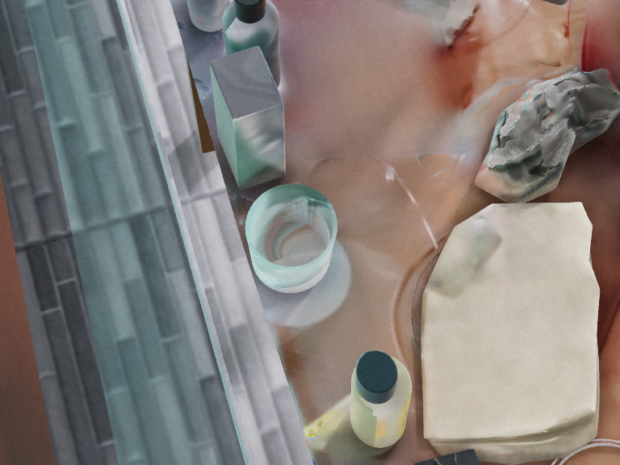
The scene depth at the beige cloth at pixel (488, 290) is 868 millimeters.
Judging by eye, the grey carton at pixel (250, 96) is 823 millimeters from the camera.
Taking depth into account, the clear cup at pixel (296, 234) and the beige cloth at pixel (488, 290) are 117 millimeters apart.
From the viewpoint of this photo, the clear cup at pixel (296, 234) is 892 millimeters away.
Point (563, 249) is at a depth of 877 millimeters.
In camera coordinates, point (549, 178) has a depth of 881 millimeters.
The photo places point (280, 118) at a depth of 834 millimeters.
